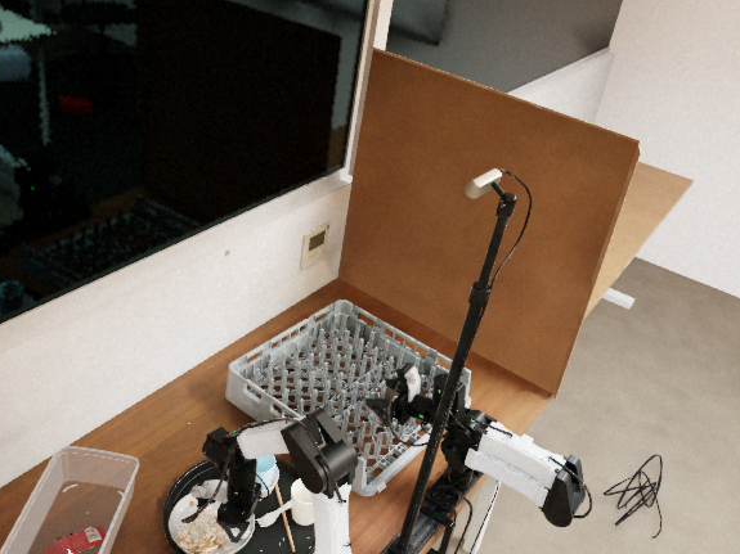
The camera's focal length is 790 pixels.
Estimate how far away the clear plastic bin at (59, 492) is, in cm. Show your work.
True size ≈ 19.2 cm
Opposite edges: (32, 491), (119, 526)
Size in the image = √((119 − 32)² + (526 − 491)²) = 94 px
Distance from the camera = focal length × true size ÷ size in the image = 790 × 19.2 ÷ 94 = 161.4 cm
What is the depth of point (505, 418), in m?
2.168
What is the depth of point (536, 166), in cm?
207.4
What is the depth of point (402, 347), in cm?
229.0
